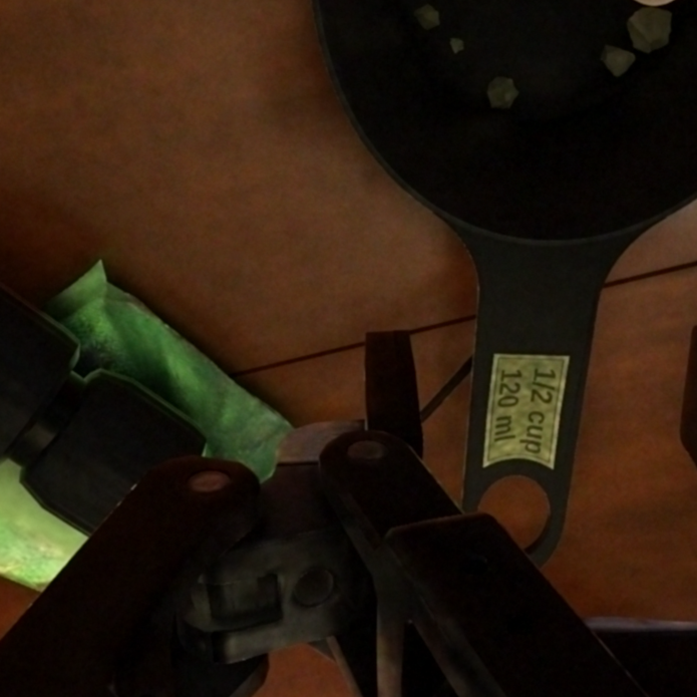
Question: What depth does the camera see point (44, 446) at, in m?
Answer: 0.203 m.

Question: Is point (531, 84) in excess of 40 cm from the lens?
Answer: No.

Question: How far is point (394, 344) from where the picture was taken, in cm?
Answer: 15.7 cm.

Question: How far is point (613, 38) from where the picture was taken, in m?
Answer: 0.193 m.

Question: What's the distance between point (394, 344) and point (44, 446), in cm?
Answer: 8.4 cm.

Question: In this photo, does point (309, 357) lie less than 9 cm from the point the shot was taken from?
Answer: No.

